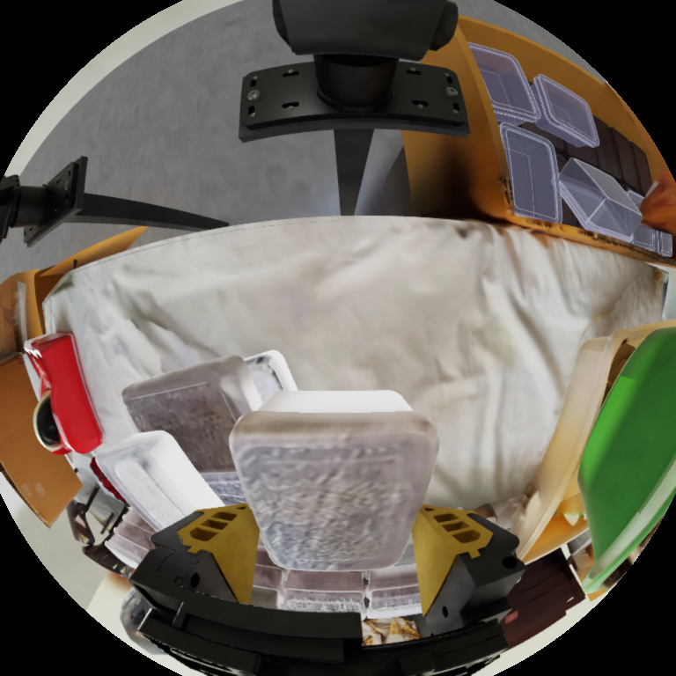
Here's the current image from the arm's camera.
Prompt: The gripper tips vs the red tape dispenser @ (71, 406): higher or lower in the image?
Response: Lower

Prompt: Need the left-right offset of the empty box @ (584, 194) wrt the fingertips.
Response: Right: 30.2 cm

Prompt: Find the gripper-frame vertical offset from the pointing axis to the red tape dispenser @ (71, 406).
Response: Down: 1.9 cm

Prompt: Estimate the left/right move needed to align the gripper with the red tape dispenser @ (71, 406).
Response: Left: 42.5 cm

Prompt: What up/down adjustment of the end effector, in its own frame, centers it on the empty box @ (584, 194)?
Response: Up: 27.0 cm

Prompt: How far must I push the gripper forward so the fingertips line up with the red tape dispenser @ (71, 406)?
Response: 12.1 cm

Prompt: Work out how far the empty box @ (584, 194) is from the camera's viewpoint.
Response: 17.1 cm

